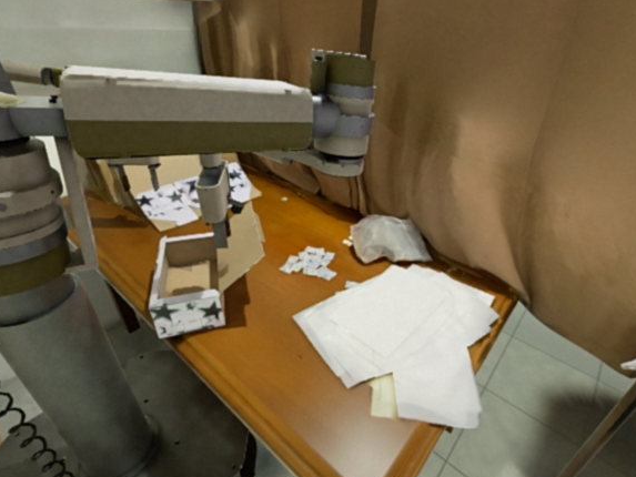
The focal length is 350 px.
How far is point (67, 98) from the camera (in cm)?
26.1
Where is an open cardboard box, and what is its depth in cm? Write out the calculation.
Location: (194, 301)
Endpoints: (149, 299), (263, 251)
Size in pixels = √((263 − 149)² + (299 − 251)²) = 124 px
Physical size ≈ 27.1 cm
Distance from the camera = focal length × physical size ÷ size in pixels = 350 × 27.1 ÷ 124 = 76.5 cm
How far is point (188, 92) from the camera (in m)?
0.304
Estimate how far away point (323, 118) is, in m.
0.396
